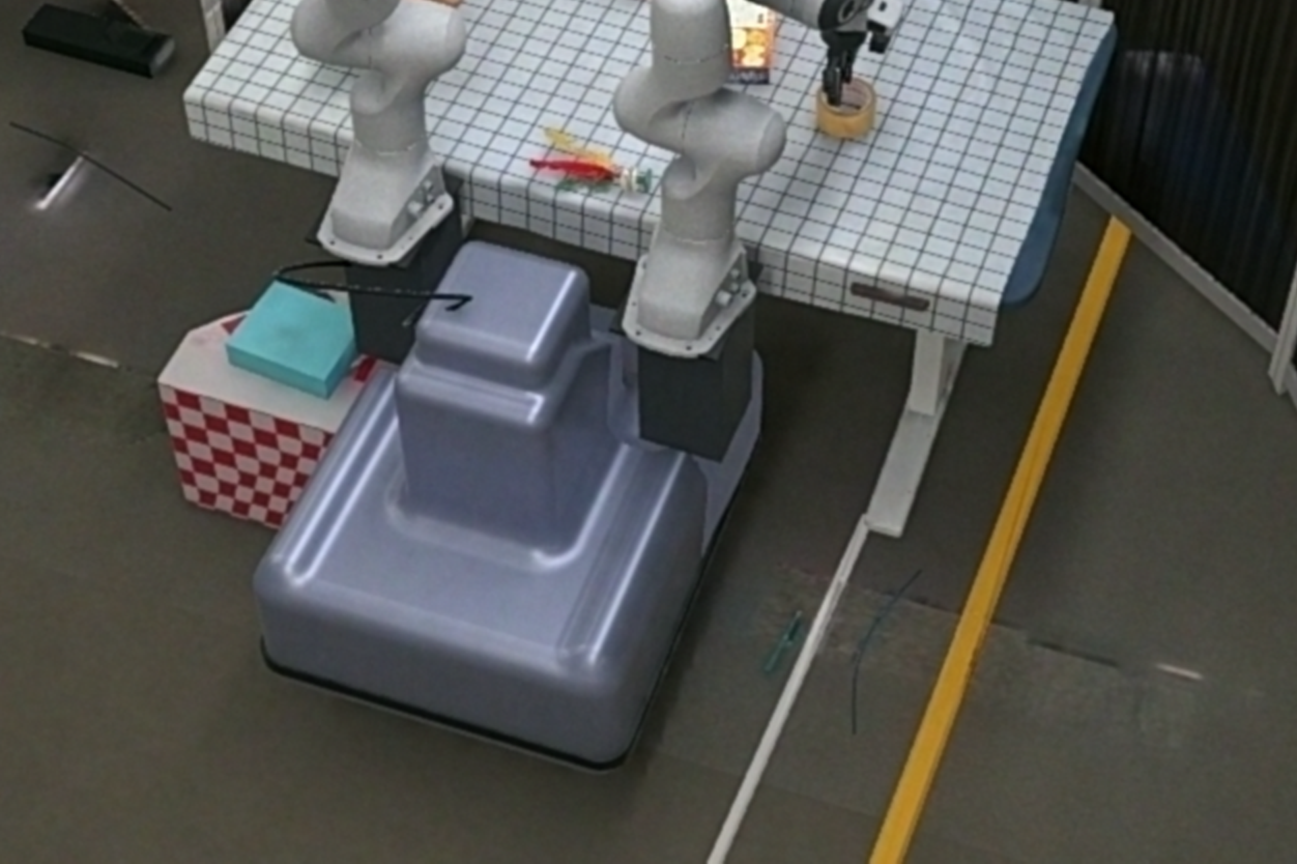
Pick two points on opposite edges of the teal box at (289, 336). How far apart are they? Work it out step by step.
True size ≈ 19.8 cm
Endpoints: (243, 319), (355, 361)
Apparent size = sqrt((355 - 243)^2 + (361 - 319)^2) = 120 px
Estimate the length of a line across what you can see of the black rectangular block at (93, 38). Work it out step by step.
True size ≈ 31.8 cm
Endpoints: (27, 21), (169, 59)
Apparent size = sqrt((169 - 27)^2 + (59 - 21)^2) = 147 px
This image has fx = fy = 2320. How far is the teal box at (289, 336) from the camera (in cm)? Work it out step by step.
Distance = focal length * true size / apparent size = 2320 * 19.8 / 120 = 382.8 cm
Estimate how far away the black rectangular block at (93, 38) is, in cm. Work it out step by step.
Distance = focal length * true size / apparent size = 2320 * 31.8 / 147 = 501.9 cm
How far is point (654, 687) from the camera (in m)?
3.627
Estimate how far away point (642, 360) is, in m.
3.562
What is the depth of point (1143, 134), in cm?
439.5
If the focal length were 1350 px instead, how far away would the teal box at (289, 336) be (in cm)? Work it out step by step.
Distance = focal length * true size / apparent size = 1350 * 19.8 / 120 = 222.8 cm
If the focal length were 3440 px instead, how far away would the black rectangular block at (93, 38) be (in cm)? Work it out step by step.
Distance = focal length * true size / apparent size = 3440 * 31.8 / 147 = 744.2 cm
